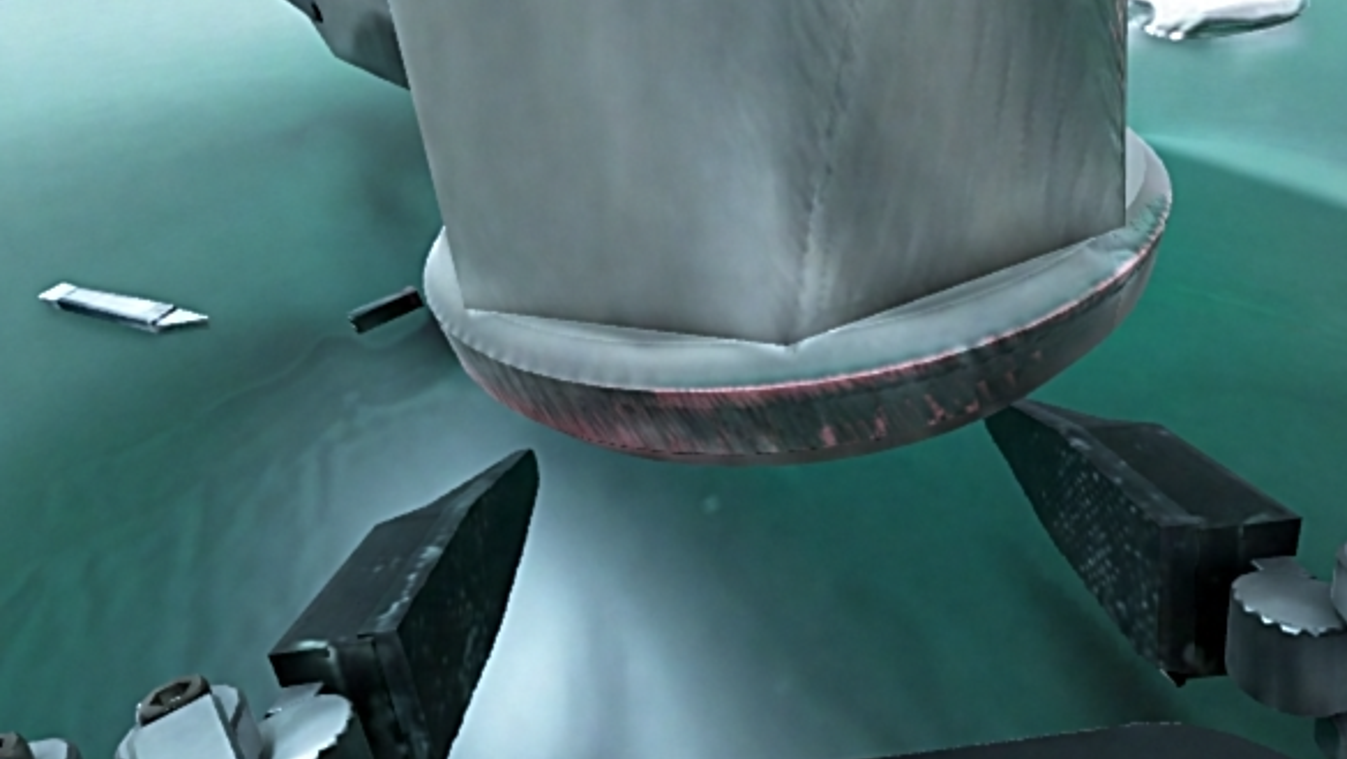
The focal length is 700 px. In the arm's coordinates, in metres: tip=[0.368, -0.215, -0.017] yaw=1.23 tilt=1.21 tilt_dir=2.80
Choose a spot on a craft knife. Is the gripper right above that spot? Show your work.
Craft knife: pixel (79, 303)
Going straight down, the gripper lands at: (765, 527)
Error right in the picture ≈ -0.251 m
Error up in the picture ≈ 0.138 m
Picture right, in the arm's axes = (cos(yaw), sin(yaw)) = (cos(1.23), sin(1.23)) = (0.334, 0.942)
Picture up, in the arm's axes = (-sin(yaw), cos(yaw)) = (-0.942, 0.334)
Move = error right × picture right + error up × picture up = -0.251 × (0.334, 0.942) + 0.138 × (-0.942, 0.334) = (-0.214, -0.190) m
Goal = tip + move = (0.368, -0.215) + (-0.214, -0.190) = (0.154, -0.405) m
Distance to move = √((-0.214)² + (-0.190)²) = 0.286 m
Lined up (within 0.02 m)? 0.286 ≥ 0.02, so no
